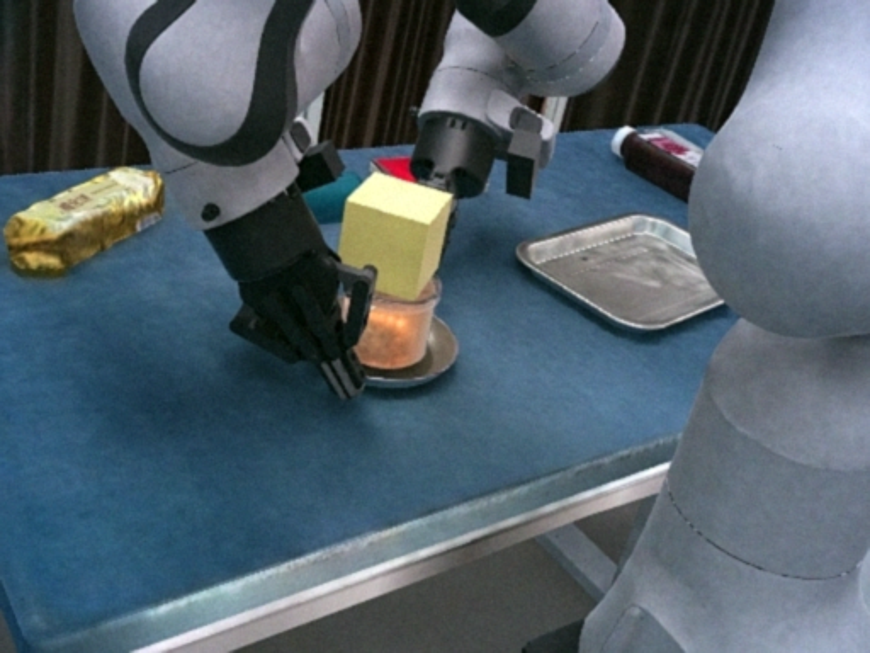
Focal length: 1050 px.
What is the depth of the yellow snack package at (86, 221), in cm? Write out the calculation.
True span ≈ 6.5 cm
Edges: (72, 187), (100, 251)
Span in pixels = sqrt((100 - 72)^2 + (251 - 187)^2) = 70 px
Depth = focal length * true span / span in pixels = 1050 * 6.5 / 70 = 97.5 cm
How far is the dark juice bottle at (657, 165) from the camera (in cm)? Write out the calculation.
True span ≈ 6.8 cm
Edges: (649, 183), (672, 139)
Span in pixels = sqrt((672 - 649)^2 + (183 - 139)^2) = 50 px
Depth = focal length * true span / span in pixels = 1050 * 6.8 / 50 = 142.8 cm
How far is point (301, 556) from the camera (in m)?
0.680
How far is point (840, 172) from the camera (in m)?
0.373
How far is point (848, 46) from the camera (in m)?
0.394
